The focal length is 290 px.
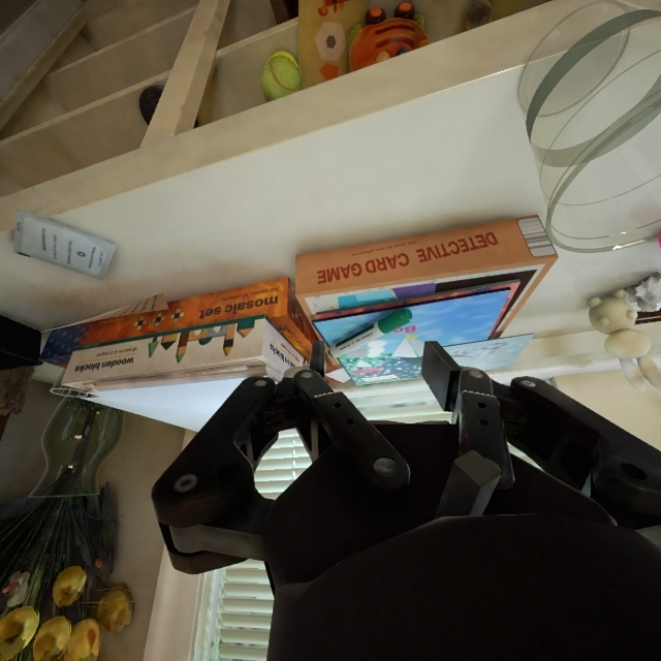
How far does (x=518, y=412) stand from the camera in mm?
120

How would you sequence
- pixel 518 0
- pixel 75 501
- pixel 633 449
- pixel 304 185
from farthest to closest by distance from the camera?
1. pixel 75 501
2. pixel 518 0
3. pixel 304 185
4. pixel 633 449

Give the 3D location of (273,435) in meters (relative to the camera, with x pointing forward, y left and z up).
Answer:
(0.122, 0.024, -0.043)

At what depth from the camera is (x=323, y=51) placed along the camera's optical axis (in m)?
0.460

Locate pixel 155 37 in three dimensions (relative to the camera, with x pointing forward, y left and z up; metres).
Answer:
(0.652, 0.387, 0.648)

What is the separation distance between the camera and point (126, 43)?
66.0cm

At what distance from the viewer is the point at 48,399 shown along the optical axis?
651 mm

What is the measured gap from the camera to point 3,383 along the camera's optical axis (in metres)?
0.509

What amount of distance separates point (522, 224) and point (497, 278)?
0.054 m

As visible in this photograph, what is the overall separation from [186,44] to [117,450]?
79.3 centimetres

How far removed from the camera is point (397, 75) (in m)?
0.206

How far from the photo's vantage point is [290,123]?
0.217 metres

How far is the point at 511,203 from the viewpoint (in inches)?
10.43

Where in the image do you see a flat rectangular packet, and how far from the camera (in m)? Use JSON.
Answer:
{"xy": [48, 240], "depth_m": 0.274}

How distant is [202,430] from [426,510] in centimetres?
6.7

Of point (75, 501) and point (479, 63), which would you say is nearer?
point (479, 63)

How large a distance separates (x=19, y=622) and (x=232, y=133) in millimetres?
590

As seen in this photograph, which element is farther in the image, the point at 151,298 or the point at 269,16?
the point at 269,16
